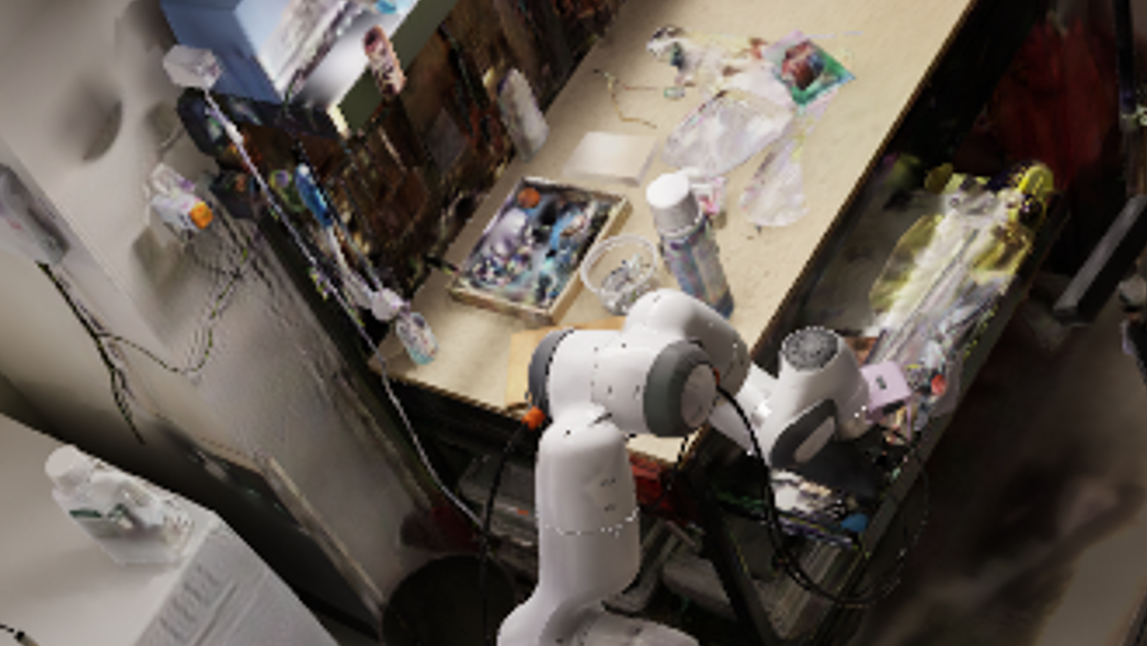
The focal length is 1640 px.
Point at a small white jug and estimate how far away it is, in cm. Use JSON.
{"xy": [109, 505], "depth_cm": 240.1}
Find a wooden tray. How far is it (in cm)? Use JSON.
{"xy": [481, 262], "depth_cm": 263.7}
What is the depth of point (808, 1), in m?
2.687
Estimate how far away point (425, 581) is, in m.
2.979
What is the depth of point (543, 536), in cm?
181.8
